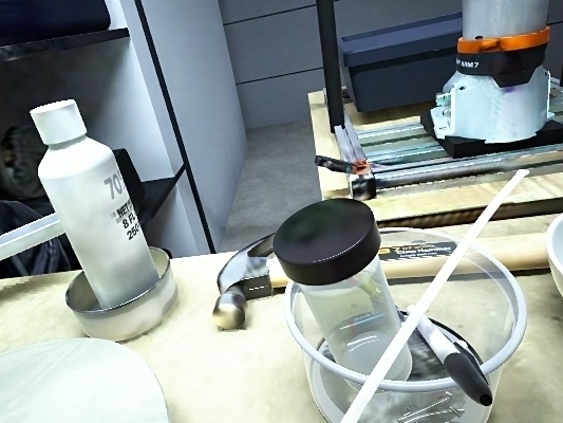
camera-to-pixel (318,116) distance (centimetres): 114.2
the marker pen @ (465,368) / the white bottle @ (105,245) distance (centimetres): 23.0
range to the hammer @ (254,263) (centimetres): 31.8
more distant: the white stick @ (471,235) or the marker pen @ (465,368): white stick
